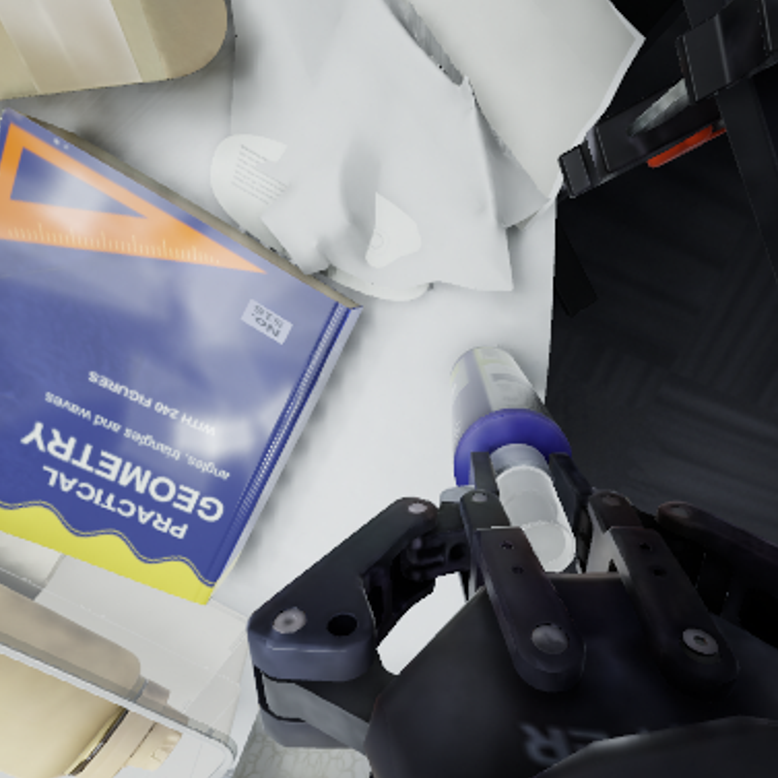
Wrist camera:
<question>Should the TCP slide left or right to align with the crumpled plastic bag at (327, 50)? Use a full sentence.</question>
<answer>The crumpled plastic bag at (327, 50) is positioned to the gripper's left.</answer>
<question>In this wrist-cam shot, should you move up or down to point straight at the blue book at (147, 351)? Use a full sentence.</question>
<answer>Aiming the end effector at the blue book at (147, 351) requires, in the camera image, a move up.</answer>
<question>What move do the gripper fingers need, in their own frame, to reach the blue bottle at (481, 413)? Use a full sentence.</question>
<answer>Seen from the gripper's frame, the fingertips reach the blue bottle at (481, 413) by moving 1.3 cm left, 2.0 cm up and 1.6 cm forward.</answer>
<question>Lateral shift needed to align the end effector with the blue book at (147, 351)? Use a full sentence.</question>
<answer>Laterally, the blue book at (147, 351) lies away from the gripper tips by 20.0 cm left.</answer>
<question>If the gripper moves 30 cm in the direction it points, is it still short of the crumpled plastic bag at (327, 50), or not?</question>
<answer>no</answer>
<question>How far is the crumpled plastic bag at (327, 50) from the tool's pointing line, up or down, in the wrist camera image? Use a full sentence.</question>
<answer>To bring the jaws onto the crumpled plastic bag at (327, 50) vertically in the wrist view, the gripper should travel 18.6 cm up.</answer>
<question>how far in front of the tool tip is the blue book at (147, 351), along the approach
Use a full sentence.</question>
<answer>The gripper's remaining advance to be level with the blue book at (147, 351) is 9.9 cm.</answer>
